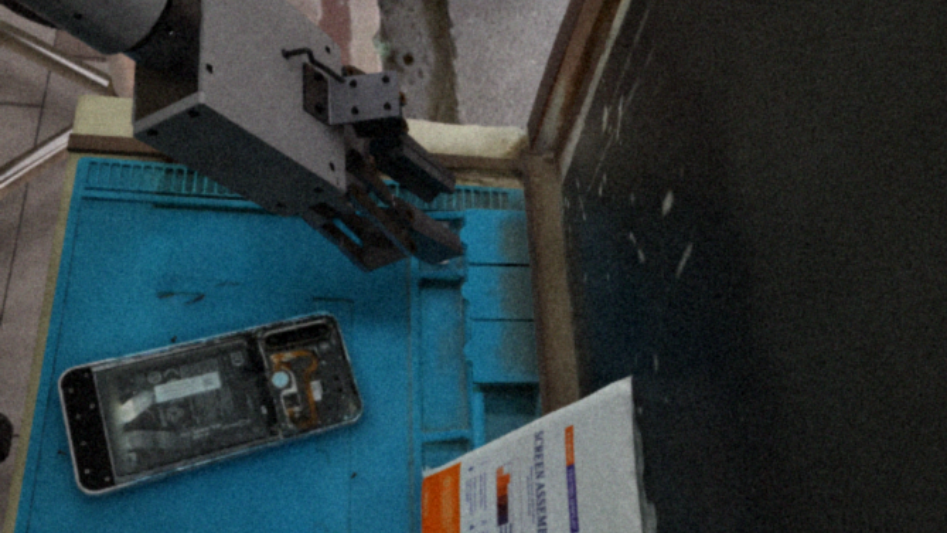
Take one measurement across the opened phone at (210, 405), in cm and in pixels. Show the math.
True size: about 7.6 cm
Edge pixels: (194, 338), (224, 460)
Apparent size = sqrt((224 - 194)^2 + (460 - 338)^2) = 126 px
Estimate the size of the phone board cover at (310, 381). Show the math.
True size: about 6.9 cm
Edge pixels: (294, 320), (323, 426)
Apparent size = sqrt((323 - 294)^2 + (426 - 320)^2) = 110 px
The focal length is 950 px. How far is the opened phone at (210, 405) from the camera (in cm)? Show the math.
Depth = focal length * true size / apparent size = 950 * 7.6 / 126 = 57.3 cm
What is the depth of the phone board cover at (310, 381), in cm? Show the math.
Depth = focal length * true size / apparent size = 950 * 6.9 / 110 = 59.6 cm
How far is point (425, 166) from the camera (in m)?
0.56
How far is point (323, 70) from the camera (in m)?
0.46
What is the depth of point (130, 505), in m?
0.51
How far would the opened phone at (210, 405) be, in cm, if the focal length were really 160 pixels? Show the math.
Depth = focal length * true size / apparent size = 160 * 7.6 / 126 = 9.7 cm
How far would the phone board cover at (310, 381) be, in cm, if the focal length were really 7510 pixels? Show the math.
Depth = focal length * true size / apparent size = 7510 * 6.9 / 110 = 471.1 cm
